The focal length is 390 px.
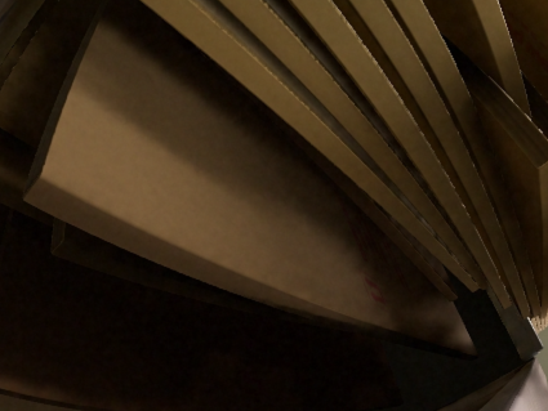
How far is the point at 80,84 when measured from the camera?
0.257 ft

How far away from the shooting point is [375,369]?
0.341 m

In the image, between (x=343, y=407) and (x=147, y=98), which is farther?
(x=343, y=407)

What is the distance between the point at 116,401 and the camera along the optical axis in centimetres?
13.5

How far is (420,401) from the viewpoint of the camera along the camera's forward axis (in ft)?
1.582

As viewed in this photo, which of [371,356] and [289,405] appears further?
[371,356]

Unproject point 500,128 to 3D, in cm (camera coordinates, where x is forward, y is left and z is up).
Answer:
(11.1, -7.5, 2.4)

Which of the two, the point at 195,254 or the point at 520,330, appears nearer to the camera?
the point at 195,254

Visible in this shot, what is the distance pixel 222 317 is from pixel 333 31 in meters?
0.173

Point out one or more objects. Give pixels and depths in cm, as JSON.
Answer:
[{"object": "flat carton", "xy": [348, 56], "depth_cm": 10.4}]

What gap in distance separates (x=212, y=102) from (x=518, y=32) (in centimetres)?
13.1

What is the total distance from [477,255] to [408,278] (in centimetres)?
4.8

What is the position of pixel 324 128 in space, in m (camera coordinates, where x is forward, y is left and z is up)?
(0.125, -0.017, 0.025)

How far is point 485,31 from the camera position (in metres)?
0.096

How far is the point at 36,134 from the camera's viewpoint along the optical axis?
0.125 meters

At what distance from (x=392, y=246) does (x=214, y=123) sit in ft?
0.543

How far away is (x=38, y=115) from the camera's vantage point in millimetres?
128

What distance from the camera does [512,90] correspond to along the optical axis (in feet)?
0.374
